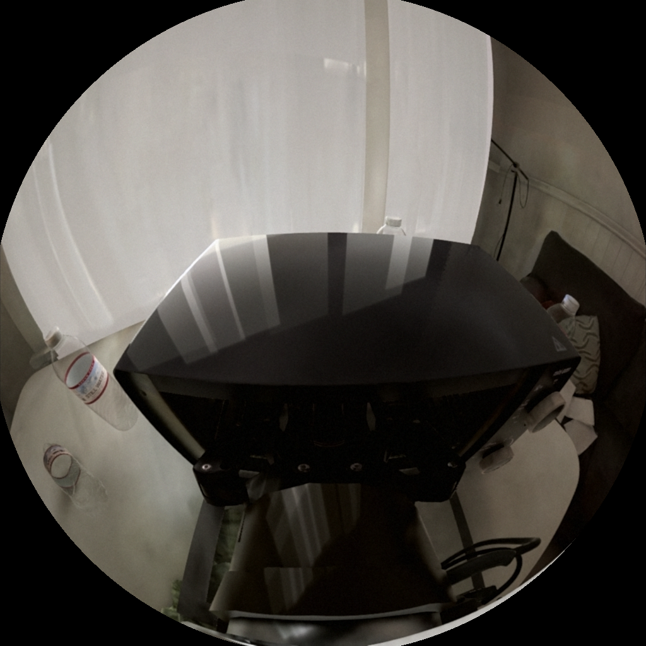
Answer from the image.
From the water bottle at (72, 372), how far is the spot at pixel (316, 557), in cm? 32.2 centimeters.
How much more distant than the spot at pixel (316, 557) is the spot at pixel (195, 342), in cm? 8.4 centimeters.
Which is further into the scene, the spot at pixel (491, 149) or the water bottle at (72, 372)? The spot at pixel (491, 149).
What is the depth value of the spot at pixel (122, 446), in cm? 22.1 centimeters.
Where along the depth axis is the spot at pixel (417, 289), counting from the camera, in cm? 15.8 centimeters.
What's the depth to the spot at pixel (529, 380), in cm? 11.5 centimeters.
